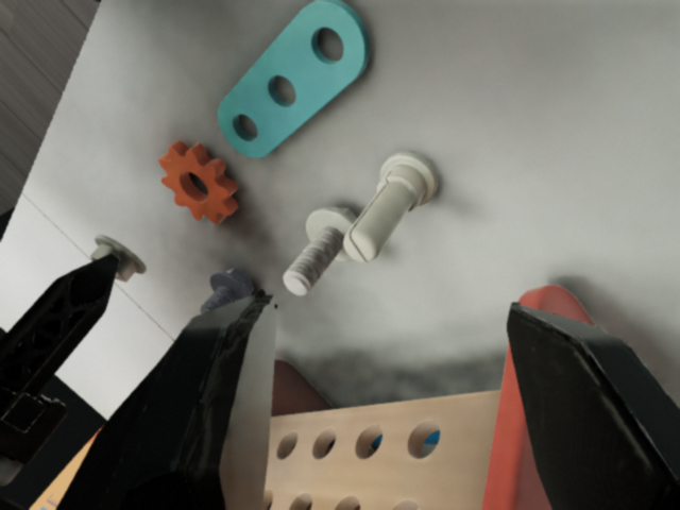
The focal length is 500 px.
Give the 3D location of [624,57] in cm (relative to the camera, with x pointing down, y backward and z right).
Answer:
(-6.6, -16.9, 9.6)

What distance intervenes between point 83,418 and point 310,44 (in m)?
1.791

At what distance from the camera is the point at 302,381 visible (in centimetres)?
40.2

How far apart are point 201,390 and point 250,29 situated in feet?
0.679

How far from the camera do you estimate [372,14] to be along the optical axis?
0.653 feet

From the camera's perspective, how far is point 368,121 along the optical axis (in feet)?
0.756

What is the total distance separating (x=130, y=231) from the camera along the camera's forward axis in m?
0.392

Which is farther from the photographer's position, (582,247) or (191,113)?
(191,113)

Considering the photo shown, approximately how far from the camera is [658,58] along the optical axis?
16.4 centimetres

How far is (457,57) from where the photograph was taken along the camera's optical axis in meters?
0.194

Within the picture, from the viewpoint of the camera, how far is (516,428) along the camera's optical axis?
0.177 meters

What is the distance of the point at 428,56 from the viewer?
199 mm

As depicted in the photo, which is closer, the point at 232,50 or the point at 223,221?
the point at 232,50

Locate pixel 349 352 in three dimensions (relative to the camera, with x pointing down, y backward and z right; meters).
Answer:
(0.069, -0.355, 0.006)

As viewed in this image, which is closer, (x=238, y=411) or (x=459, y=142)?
(x=238, y=411)

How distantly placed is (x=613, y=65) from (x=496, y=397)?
0.130 meters

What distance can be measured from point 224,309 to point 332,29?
0.509ft
